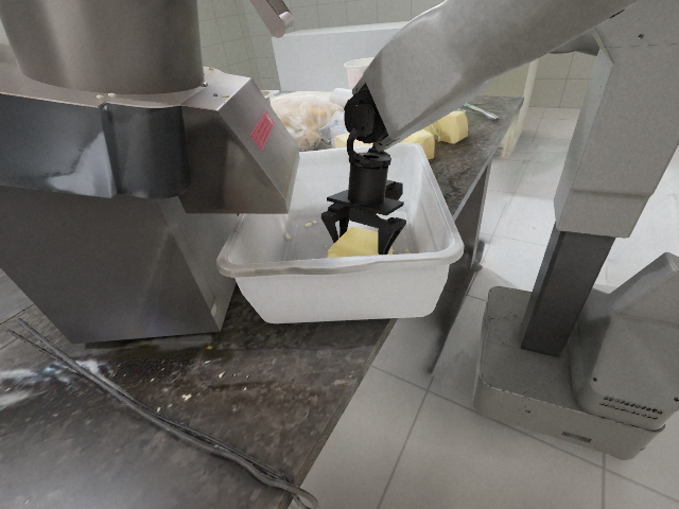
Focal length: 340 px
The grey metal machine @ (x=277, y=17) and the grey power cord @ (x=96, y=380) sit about 53.7 cm from each other.
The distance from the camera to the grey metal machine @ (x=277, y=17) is 35.2 cm.
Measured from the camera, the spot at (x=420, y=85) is 35.3 cm away.
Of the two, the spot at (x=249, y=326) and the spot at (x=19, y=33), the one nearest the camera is the spot at (x=19, y=33).
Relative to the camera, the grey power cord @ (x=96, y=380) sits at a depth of 49.4 cm.
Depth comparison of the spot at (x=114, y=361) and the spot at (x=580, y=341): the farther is the spot at (x=580, y=341).
